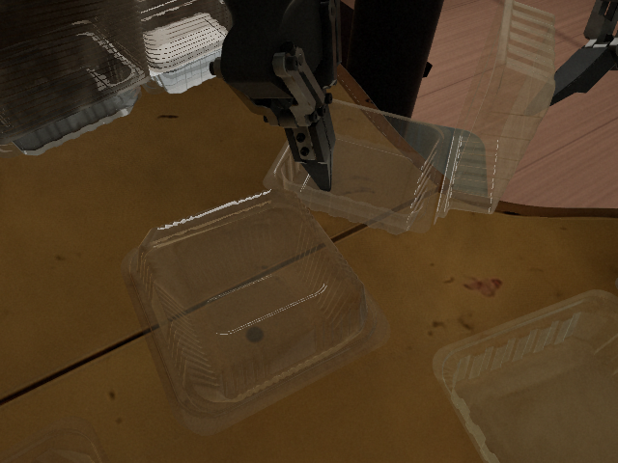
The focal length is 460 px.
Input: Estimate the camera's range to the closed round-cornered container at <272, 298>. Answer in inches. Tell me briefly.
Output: Roughly 8 in from the viewpoint.
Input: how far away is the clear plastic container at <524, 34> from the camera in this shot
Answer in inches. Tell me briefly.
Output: The depth is 9 in.
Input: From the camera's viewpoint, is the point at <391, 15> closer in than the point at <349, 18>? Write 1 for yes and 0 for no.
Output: 1
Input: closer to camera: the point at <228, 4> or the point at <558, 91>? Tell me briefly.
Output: It looks like the point at <228, 4> is nearer.
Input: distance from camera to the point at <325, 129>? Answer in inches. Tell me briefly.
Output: I'd say 11 in.
